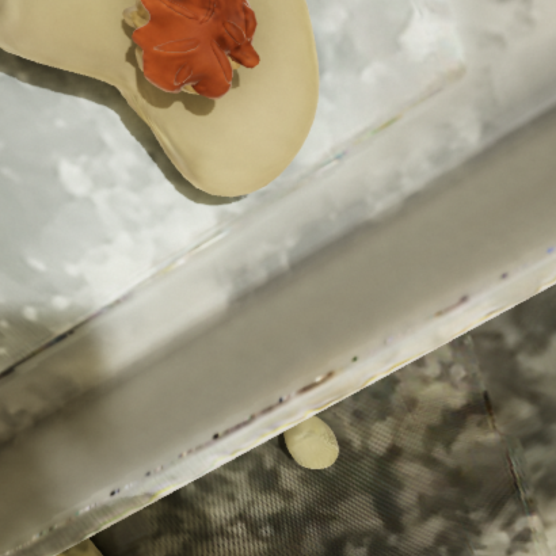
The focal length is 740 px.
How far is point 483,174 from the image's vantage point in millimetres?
165

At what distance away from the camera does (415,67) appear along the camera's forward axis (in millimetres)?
160

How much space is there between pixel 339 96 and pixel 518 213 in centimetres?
4.5

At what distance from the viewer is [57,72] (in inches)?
6.15

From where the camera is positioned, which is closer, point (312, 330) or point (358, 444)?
point (312, 330)

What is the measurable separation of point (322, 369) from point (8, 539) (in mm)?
87

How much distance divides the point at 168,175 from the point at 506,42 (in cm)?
7.9

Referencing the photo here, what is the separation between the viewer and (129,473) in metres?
0.16

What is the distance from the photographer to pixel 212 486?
0.21 m

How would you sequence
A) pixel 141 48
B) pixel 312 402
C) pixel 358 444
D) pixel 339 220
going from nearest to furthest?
1. pixel 141 48
2. pixel 312 402
3. pixel 339 220
4. pixel 358 444

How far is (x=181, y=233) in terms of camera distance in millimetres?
175

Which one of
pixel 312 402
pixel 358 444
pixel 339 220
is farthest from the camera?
pixel 358 444

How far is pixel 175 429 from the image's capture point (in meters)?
0.17

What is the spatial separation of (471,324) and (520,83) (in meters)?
0.06

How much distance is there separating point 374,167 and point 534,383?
0.08m

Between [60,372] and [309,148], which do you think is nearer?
[309,148]

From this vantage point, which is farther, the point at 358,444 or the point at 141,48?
the point at 358,444

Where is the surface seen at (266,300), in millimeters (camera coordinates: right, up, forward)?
(-3, -5, 178)

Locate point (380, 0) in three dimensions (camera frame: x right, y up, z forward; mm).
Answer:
(21, 57, 153)

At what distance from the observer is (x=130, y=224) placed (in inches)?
6.81

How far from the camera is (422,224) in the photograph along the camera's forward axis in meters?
0.17

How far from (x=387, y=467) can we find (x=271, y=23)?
0.13 m

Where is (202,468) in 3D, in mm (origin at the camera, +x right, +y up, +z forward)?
(-16, -42, 159)
